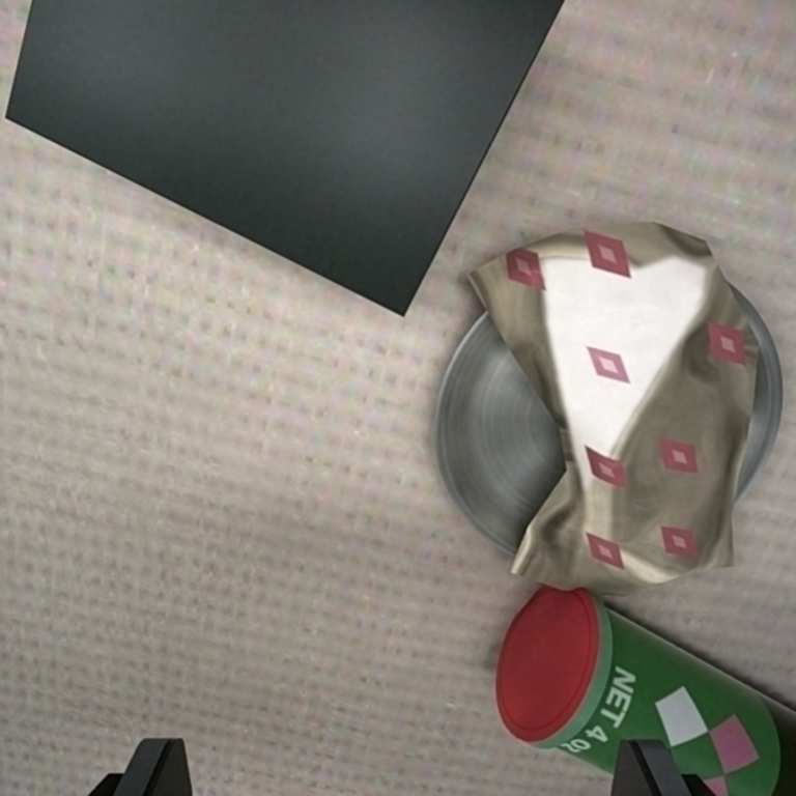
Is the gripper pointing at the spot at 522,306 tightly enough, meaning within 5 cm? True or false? False.
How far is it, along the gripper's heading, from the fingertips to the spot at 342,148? 5.8 cm.
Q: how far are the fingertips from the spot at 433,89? 14.5 cm.
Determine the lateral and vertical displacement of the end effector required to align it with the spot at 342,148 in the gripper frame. Left by 1.4 cm; up by 12.0 cm.
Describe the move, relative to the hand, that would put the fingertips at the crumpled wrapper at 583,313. Right by 6.4 cm; up by 7.2 cm; forward by 10.3 cm.
